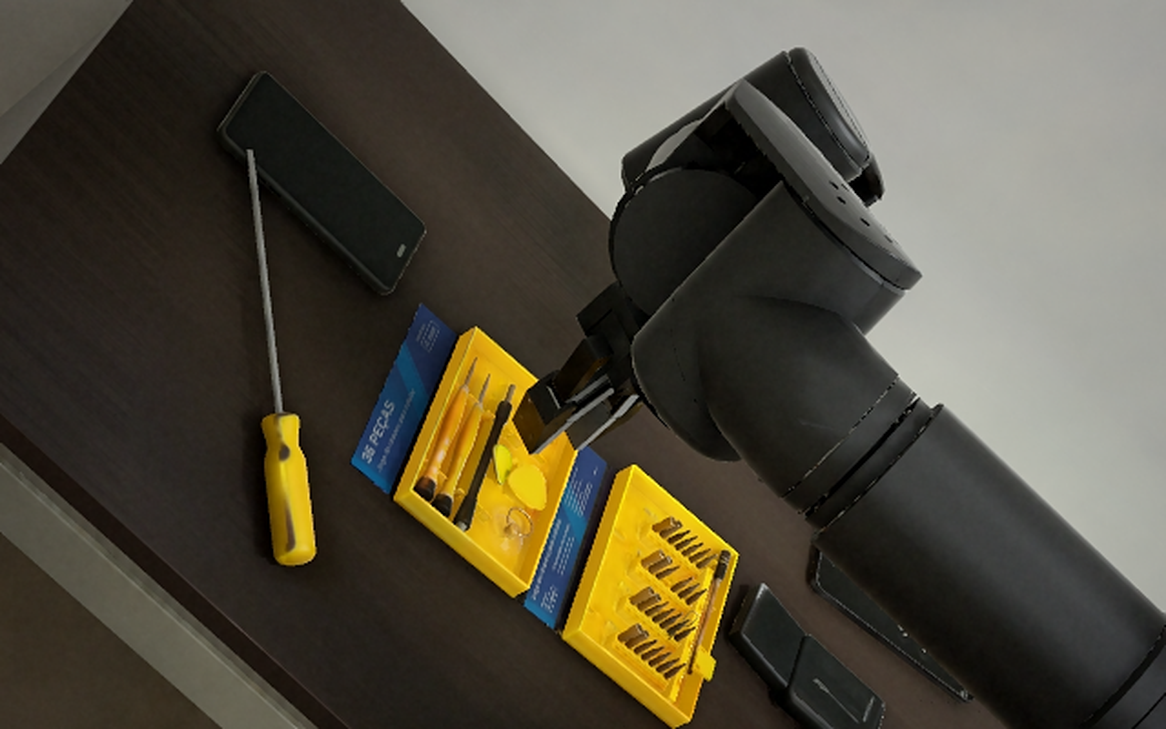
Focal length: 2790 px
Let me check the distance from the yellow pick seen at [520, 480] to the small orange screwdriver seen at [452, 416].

0.06 metres.

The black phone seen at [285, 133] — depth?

1.74 metres.

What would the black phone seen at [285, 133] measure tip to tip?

0.15 metres.

